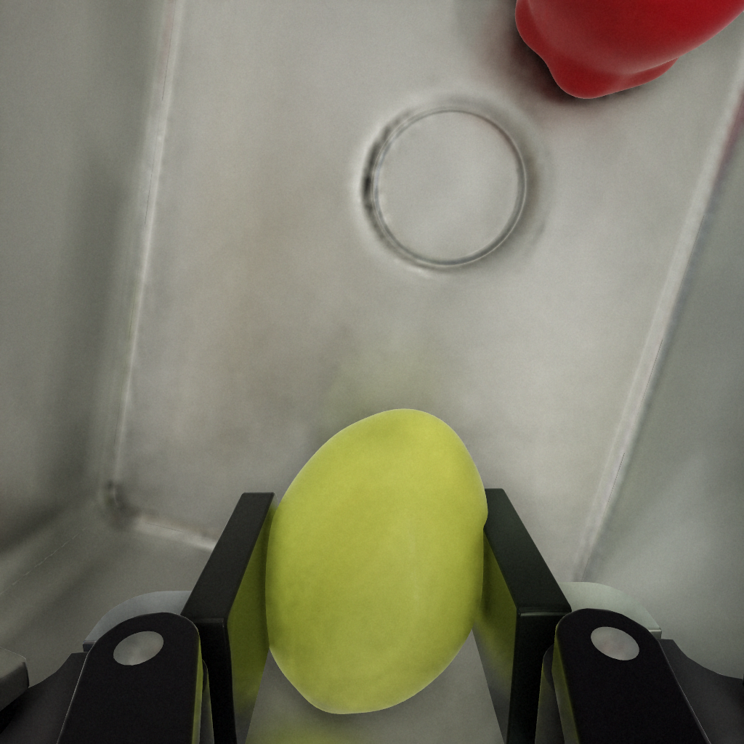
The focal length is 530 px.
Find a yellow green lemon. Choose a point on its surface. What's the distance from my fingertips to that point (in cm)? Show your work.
Where the fingertips would meet: pixel (371, 539), depth: about 10.5 cm
Yellow green lemon: pixel (357, 527), depth: about 7.9 cm
Forward = object depth - fingertip depth = 7.9 - 10.5 = -2.6 cm
Right of the fingertips: about -0.2 cm
Down from the fingertips: about -1.0 cm
Straight-line distance = sqrt(forward^2 + right^2 + down^2) = sqrt((-2.6)^2 + (-0.2)^2 + (-1.0)^2) = 2.8 cm
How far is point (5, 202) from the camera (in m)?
0.09
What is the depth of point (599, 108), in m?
0.12
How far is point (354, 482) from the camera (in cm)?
8.1
